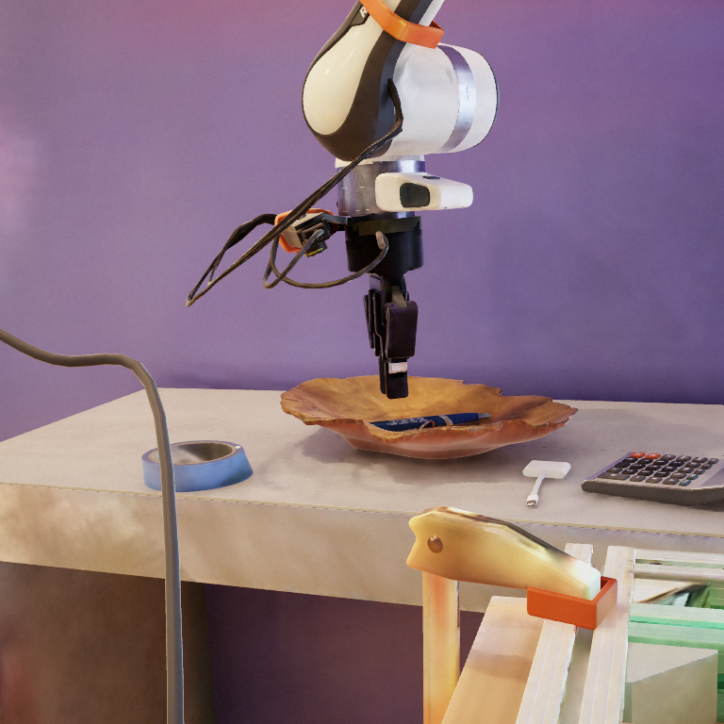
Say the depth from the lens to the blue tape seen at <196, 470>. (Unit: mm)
921 mm
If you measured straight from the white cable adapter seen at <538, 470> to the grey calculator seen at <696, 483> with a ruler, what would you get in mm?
145 mm
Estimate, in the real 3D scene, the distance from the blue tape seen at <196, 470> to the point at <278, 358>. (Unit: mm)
450 mm
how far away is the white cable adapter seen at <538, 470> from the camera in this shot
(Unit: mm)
918 mm
